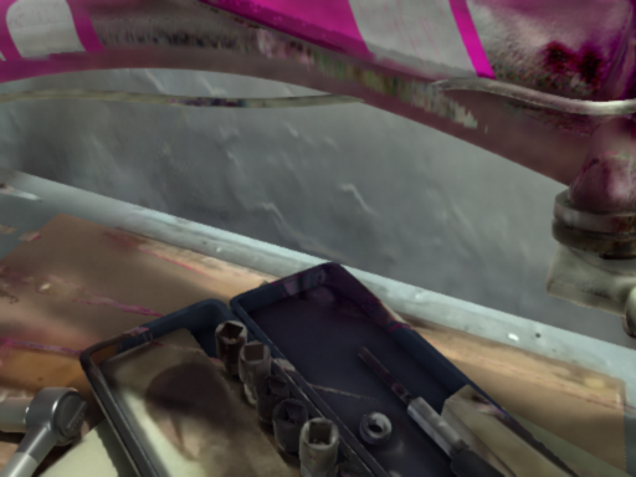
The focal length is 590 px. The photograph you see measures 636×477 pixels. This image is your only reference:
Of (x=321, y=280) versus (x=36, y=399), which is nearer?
(x=36, y=399)

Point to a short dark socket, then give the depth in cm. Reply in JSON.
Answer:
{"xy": [278, 390], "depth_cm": 37.3}

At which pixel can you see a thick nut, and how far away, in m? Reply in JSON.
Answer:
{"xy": [367, 434], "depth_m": 0.364}

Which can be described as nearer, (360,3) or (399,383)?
(360,3)

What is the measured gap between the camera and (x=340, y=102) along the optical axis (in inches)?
10.16

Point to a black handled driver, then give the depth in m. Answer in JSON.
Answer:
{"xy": [470, 465], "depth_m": 0.340}

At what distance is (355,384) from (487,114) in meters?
0.230

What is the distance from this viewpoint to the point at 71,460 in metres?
0.356

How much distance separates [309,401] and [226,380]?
2.44 inches

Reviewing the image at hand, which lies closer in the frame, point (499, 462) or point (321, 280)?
point (499, 462)

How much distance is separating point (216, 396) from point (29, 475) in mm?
112

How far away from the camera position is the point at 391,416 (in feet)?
1.261

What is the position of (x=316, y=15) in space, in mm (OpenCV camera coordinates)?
(-1, -88, 232)

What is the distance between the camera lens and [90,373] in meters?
0.373

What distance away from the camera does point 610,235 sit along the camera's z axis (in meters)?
0.232

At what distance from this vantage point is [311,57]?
0.805 ft

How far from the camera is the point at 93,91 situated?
289 mm

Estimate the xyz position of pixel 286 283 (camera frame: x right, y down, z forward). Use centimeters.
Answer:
(-2.5, 3.6, 46.0)

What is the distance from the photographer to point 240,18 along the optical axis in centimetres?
24.6

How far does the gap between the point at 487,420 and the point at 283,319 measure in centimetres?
16.4

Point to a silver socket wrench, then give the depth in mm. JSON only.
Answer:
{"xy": [47, 408], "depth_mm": 352}
